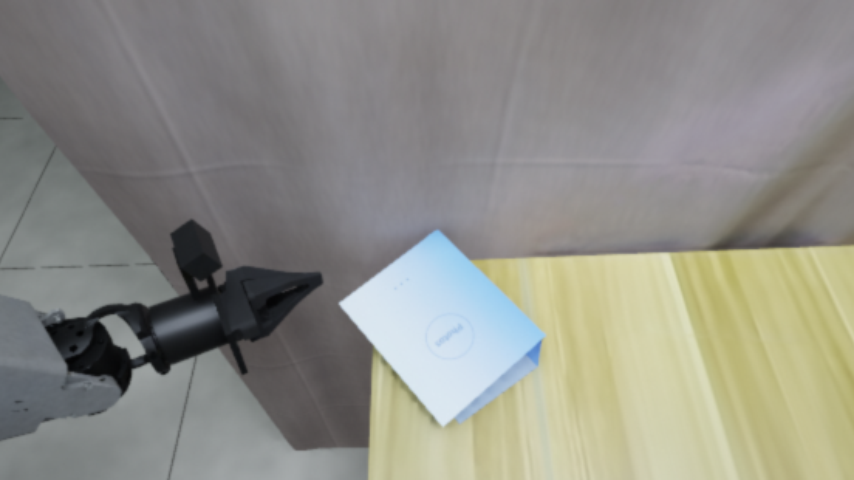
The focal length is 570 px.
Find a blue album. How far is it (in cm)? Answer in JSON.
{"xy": [458, 333], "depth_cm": 50.4}
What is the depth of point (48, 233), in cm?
158.1
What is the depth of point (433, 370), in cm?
49.2
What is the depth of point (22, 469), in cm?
121.6
